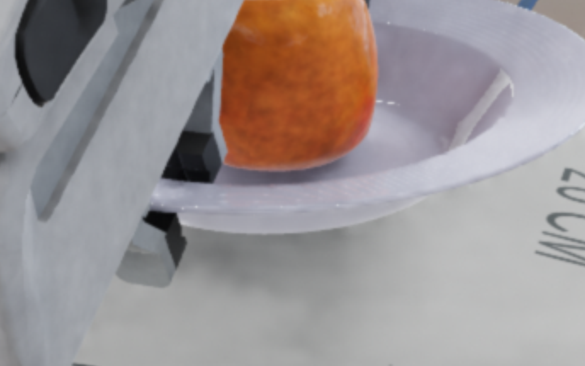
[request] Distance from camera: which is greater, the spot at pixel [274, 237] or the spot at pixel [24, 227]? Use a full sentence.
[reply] Of the spot at pixel [274, 237] and the spot at pixel [24, 227], the one with the larger depth is the spot at pixel [274, 237].
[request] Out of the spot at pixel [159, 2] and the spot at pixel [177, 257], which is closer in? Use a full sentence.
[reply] When the spot at pixel [159, 2] and the spot at pixel [177, 257] are compared by distance to the camera, the closer is the spot at pixel [159, 2].
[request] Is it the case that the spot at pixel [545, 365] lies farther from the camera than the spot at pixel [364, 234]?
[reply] No
